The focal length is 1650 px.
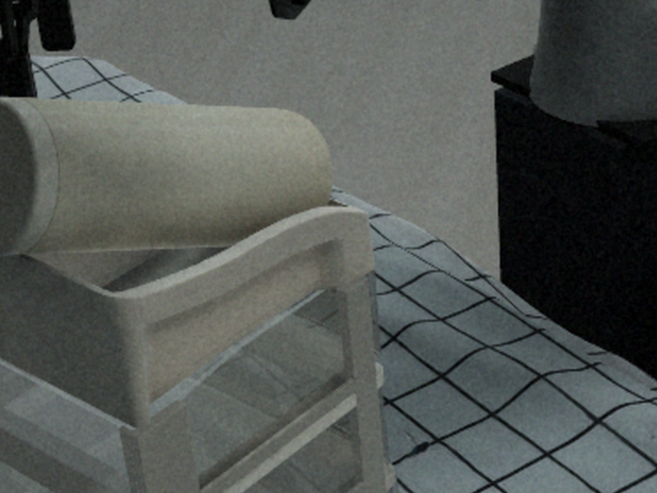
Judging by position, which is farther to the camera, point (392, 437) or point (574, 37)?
point (574, 37)

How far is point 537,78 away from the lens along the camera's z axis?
1286 mm

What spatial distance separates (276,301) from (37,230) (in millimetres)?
127

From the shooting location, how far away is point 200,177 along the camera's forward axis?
0.685 metres

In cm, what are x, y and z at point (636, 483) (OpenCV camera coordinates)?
(16.6, 12.7, 89.3)

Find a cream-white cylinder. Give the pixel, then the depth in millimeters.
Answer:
[145, 165], 663 millimeters

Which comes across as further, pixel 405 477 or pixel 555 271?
pixel 555 271

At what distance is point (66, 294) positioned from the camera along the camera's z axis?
2.138ft

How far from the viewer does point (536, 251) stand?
1.355m

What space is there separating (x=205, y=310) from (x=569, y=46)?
63.1cm

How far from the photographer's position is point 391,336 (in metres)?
1.025

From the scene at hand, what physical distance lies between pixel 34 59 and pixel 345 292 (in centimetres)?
76.4

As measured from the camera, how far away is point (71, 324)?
65.9 cm

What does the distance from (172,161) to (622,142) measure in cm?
62.5

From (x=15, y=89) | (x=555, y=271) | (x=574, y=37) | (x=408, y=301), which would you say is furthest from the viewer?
(x=555, y=271)

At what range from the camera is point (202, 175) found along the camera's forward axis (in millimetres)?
685

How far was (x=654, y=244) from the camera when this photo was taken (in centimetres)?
129.0

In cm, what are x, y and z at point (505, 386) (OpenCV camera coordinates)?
(10.4, 8.2, 96.8)
